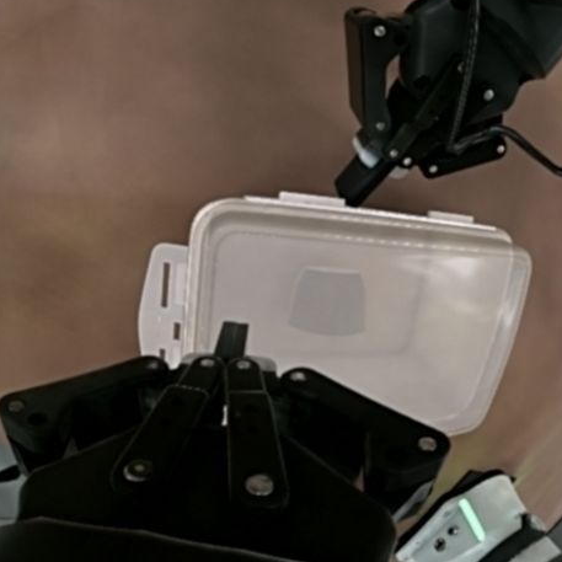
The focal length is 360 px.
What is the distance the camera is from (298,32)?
0.808ft

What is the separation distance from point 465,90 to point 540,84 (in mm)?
327

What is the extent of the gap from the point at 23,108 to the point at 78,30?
8.4 centimetres

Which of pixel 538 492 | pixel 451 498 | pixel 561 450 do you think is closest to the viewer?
pixel 451 498

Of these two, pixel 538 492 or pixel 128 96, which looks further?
pixel 538 492

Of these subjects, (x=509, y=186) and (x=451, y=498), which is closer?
(x=509, y=186)

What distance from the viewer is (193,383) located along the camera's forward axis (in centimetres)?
10.7

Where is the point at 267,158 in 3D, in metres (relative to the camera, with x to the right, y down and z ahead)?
(-0.010, -0.098, 0.273)

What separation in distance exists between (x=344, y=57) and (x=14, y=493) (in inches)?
80.09

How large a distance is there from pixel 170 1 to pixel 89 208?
0.624ft

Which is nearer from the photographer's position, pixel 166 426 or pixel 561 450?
pixel 166 426

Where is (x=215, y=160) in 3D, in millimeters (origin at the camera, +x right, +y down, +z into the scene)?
(-51, -95, 267)

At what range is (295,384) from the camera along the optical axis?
0.111 metres

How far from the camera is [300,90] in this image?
10.30 inches

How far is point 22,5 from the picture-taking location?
0.622ft

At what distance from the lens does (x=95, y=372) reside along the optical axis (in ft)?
0.338

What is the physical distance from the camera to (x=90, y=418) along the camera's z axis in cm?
10.4

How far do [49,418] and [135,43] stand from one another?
0.919 feet

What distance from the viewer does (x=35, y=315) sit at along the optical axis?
0.275 meters

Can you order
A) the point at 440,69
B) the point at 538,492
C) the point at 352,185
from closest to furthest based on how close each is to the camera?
the point at 440,69, the point at 352,185, the point at 538,492

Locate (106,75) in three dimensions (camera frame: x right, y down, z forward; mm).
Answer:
(-142, -163, 230)

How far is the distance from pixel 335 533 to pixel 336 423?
4.2cm

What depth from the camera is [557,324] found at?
0.400m
